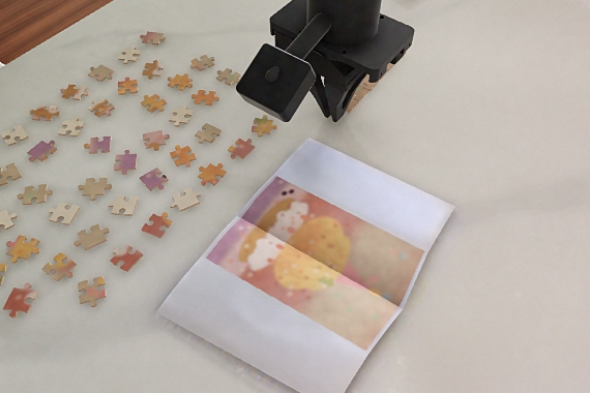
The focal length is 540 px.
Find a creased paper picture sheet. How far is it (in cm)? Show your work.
Location: (316, 243)
Opposite edges: (233, 219), (400, 312)
Apparent size = sqrt((400 - 233)^2 + (312 - 219)^2) = 191 px
Real size ≈ 15.1 cm
Distance from the camera = focal length * real size / apparent size = 540 * 15.1 / 191 = 42.7 cm
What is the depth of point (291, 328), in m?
0.377
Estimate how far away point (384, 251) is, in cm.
42.0
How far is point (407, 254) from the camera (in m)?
0.419
